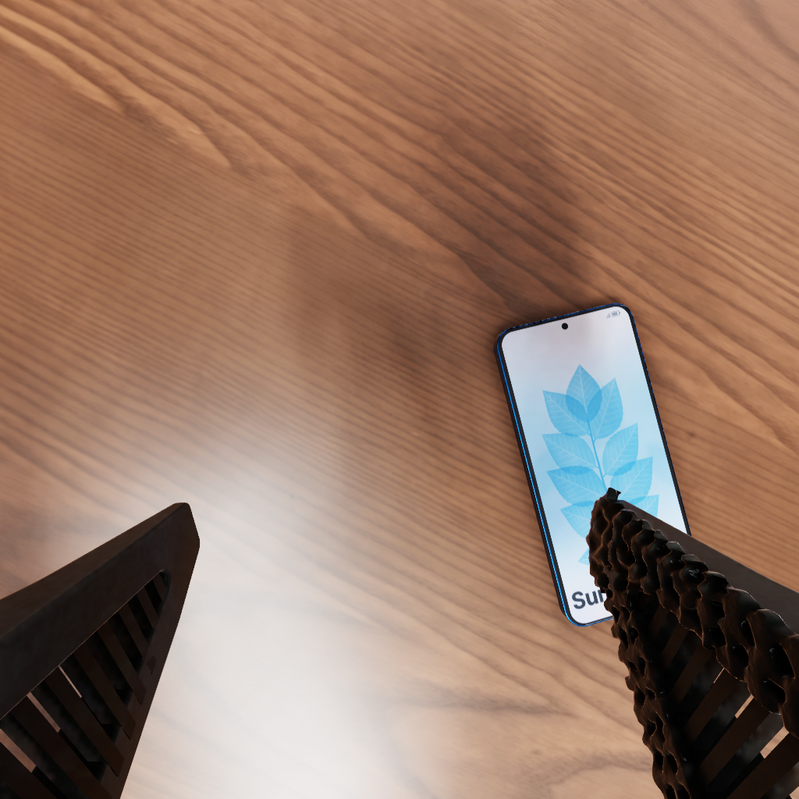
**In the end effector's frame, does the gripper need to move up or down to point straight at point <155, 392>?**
Down.

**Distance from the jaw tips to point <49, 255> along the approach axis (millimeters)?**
About 142 mm.

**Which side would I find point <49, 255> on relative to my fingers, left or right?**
Left.

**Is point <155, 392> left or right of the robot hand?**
Left.

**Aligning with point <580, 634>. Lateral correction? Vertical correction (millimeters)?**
97 mm right, 144 mm down.

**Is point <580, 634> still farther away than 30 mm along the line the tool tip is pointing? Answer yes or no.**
Yes.

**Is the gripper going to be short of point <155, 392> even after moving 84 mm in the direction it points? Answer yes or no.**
Yes.

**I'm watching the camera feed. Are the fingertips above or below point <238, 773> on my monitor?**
Above.

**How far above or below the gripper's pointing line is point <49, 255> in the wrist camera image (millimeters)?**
35 mm up.

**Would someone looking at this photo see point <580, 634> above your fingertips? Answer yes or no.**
No.

